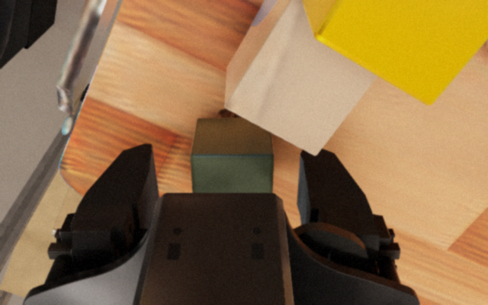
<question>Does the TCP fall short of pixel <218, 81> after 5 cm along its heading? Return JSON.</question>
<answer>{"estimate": false}</answer>
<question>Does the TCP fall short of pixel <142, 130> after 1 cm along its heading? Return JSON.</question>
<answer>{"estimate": true}</answer>
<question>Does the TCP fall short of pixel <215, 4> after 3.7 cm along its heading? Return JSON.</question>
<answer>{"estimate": false}</answer>
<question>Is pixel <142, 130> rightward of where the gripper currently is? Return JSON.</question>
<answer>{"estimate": false}</answer>
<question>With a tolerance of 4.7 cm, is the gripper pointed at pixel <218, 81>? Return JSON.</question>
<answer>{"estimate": true}</answer>
